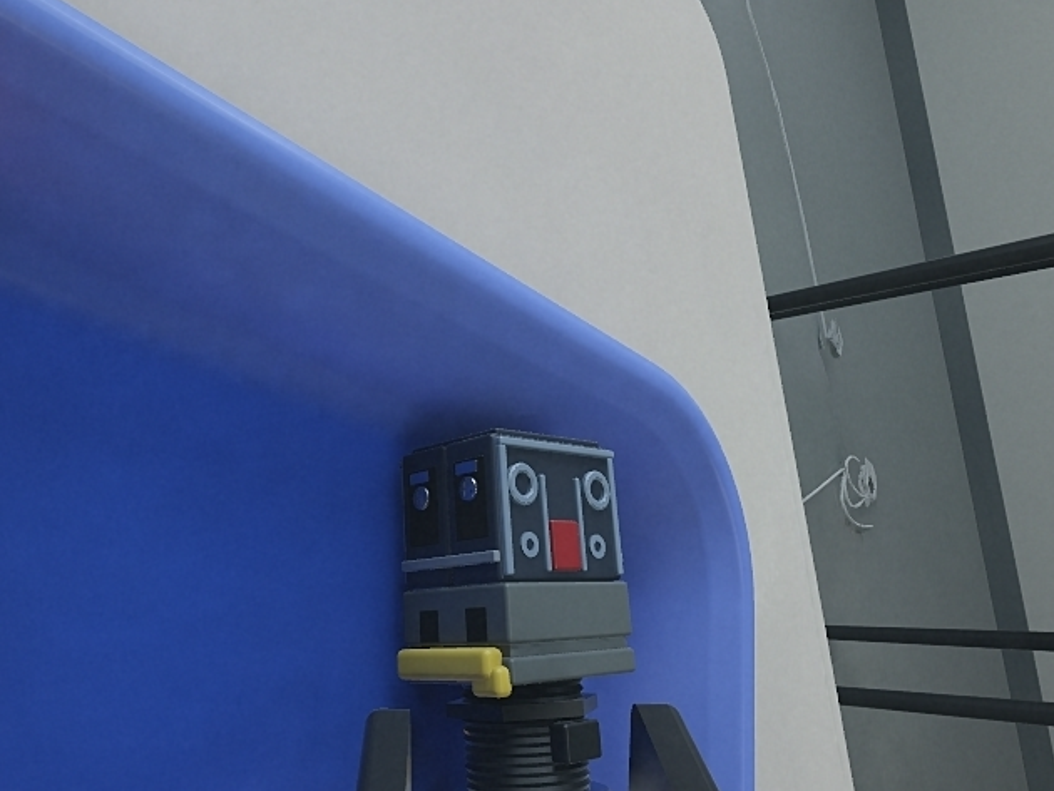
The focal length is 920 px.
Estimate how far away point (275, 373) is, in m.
0.154
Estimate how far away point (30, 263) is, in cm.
12.6
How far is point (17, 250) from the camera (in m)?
0.124
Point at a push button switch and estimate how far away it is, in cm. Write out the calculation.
Location: (549, 552)
Endpoints: (403, 633), (631, 633)
Span in pixels = 631 − 403 = 228 px
Physical span ≈ 4.1 cm
Depth = focal length × physical span ÷ span in pixels = 920 × 4.1 ÷ 228 = 16.5 cm
